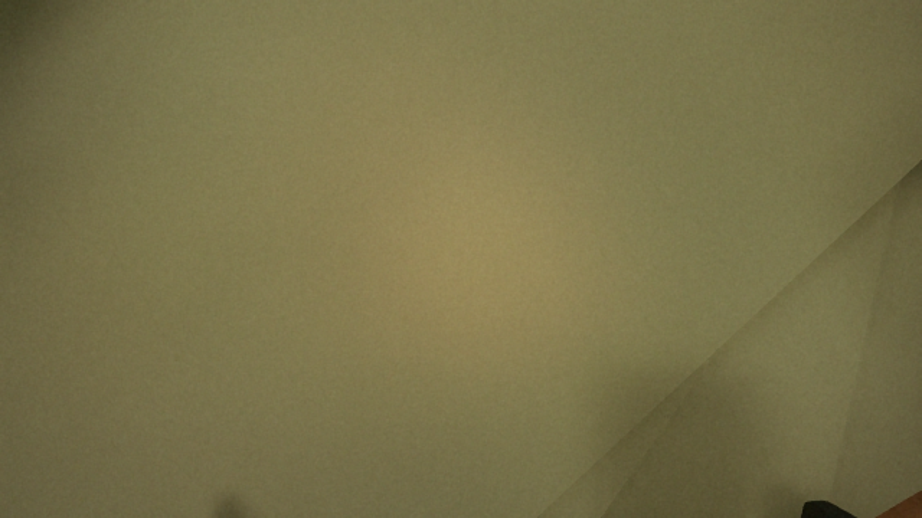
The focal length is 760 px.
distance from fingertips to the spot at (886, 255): 113 mm
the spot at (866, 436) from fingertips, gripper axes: 83 mm right, then 13 mm down, then 39 mm forward
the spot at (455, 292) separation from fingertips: 57 mm
